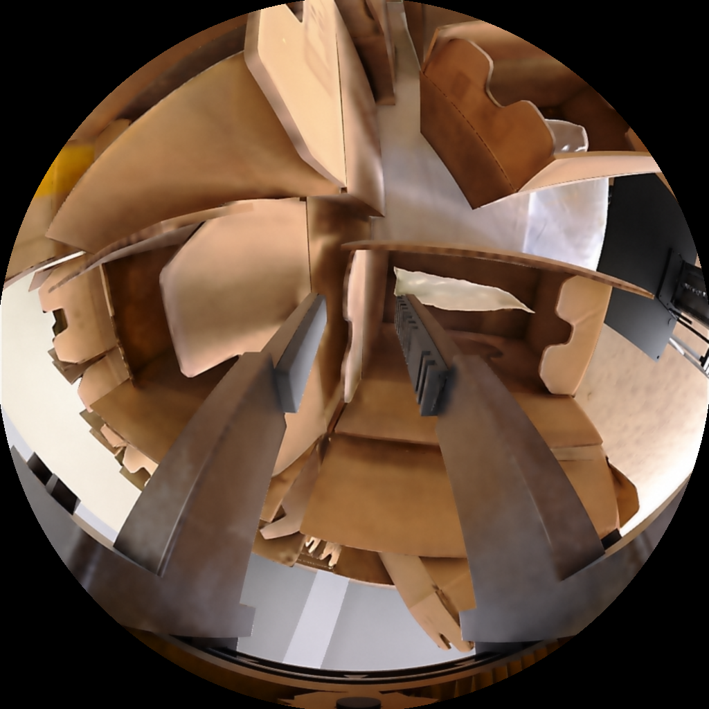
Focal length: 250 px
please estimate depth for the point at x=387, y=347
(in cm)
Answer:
It's about 21.7 cm away.
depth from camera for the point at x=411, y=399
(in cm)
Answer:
It's roughly 14.6 cm from the lens.
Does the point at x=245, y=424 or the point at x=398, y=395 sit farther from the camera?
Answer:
The point at x=398, y=395 is more distant.
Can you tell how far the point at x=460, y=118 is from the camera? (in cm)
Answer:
Its depth is about 8.4 cm.
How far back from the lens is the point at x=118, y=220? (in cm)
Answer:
It's about 7.9 cm away.
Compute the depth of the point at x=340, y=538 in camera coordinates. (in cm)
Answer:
Roughly 9.9 cm from the viewpoint.
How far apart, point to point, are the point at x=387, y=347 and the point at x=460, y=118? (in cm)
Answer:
About 18.7 cm.
